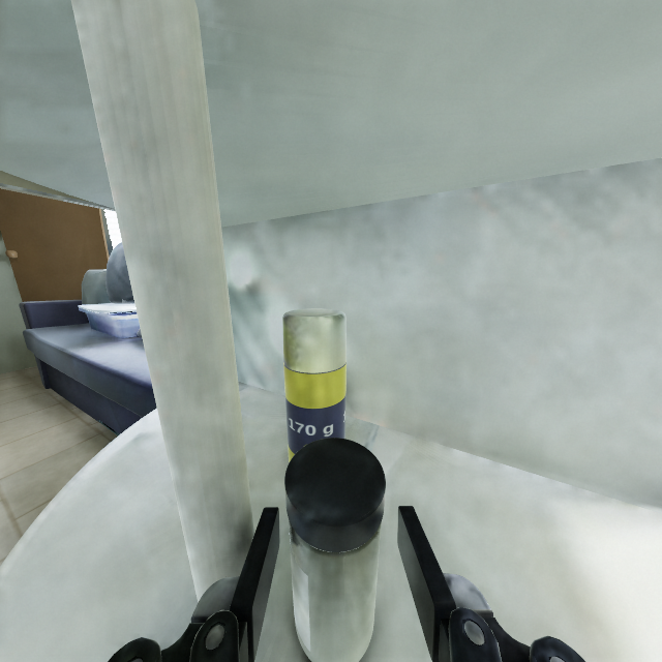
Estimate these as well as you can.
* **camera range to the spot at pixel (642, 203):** 5.7 in.
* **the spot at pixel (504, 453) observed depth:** 8.4 in.
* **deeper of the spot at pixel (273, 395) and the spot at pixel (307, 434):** The spot at pixel (273, 395).
